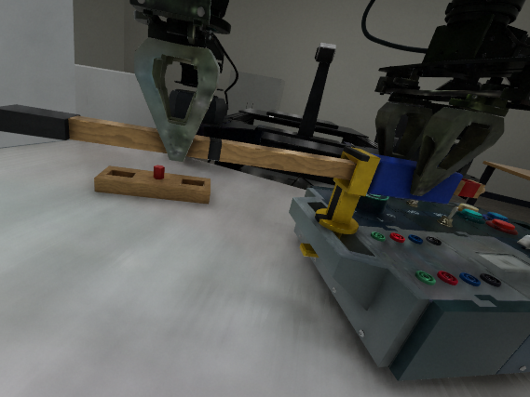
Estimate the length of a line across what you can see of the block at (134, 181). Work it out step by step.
Physical size ≈ 19.0 cm
Edge pixels: (94, 177), (210, 190)
Apparent size = √((210 − 94)² + (190 − 177)²) = 117 px
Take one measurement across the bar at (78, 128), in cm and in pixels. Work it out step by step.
Physical size ≈ 2.0 cm
Edge pixels: (77, 140), (80, 115)
Apparent size = √((80 − 77)² + (140 − 115)²) = 25 px
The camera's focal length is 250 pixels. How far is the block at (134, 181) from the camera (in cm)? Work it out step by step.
Depth = focal length × physical size / apparent size = 250 × 19.0 / 117 = 40.6 cm
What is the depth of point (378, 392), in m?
0.196
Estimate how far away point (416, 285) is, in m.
0.187
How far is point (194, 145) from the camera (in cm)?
20.1
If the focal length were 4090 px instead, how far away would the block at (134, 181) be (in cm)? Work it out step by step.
Depth = focal length × physical size / apparent size = 4090 × 19.0 / 117 = 664.2 cm
